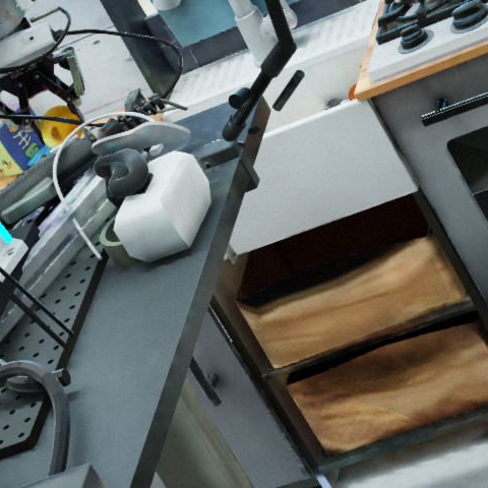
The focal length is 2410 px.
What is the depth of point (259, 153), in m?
3.141
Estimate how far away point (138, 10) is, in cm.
337.7
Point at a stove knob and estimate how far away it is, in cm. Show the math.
Position in the image: (409, 39)
Opposite edges: (400, 42), (424, 30)
Apparent size = sqrt((424 - 400)**2 + (42 - 30)**2) = 27 px
True size ~ 3.4 cm
Depth = focal length * true size / apparent size = 2410 * 3.4 / 27 = 303.5 cm
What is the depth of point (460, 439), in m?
3.389
